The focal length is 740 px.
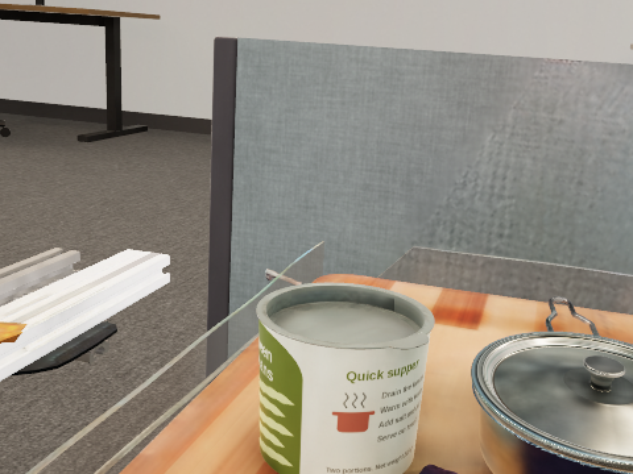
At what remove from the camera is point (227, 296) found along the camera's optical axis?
59.6cm

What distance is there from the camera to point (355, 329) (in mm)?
269

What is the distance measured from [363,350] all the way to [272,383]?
37 millimetres

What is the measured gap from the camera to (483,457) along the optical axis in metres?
0.27

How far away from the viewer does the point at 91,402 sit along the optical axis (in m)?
1.37

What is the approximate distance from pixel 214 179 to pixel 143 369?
1.02 m

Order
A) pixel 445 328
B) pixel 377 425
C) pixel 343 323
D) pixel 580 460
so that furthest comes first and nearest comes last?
1. pixel 445 328
2. pixel 343 323
3. pixel 377 425
4. pixel 580 460

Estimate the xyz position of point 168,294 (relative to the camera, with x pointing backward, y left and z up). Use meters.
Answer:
(-1.935, 0.384, -0.149)

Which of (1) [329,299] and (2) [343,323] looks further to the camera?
(1) [329,299]

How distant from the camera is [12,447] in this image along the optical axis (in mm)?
1218

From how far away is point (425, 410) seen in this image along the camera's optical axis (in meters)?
0.31

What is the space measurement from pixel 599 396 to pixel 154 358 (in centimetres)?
138.4

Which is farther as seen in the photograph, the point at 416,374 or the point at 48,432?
the point at 48,432

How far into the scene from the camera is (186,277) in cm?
207.4

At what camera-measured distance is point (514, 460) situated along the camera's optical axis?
24.4 centimetres

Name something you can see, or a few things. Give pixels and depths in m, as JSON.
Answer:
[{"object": "lid", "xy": [604, 400], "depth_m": 0.258}]

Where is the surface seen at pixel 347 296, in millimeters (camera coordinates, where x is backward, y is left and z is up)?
(-295, -12, -24)
